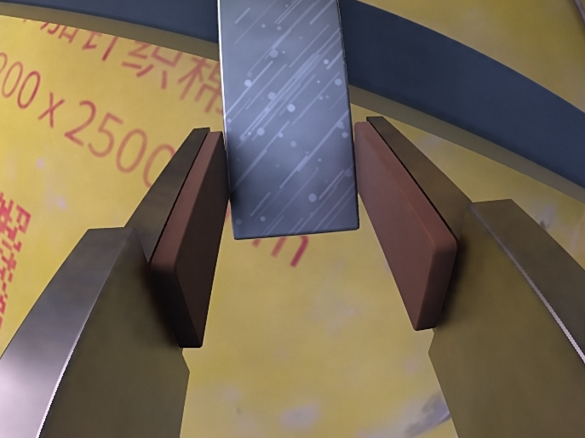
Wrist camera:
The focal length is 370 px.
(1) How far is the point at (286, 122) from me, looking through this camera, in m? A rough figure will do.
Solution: 0.08
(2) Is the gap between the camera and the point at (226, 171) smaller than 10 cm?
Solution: Yes
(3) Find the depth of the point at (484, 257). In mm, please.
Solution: 34
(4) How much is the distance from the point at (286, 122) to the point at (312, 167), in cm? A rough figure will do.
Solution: 1
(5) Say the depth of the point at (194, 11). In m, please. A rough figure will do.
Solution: 0.10
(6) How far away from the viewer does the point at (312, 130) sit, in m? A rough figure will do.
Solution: 0.08
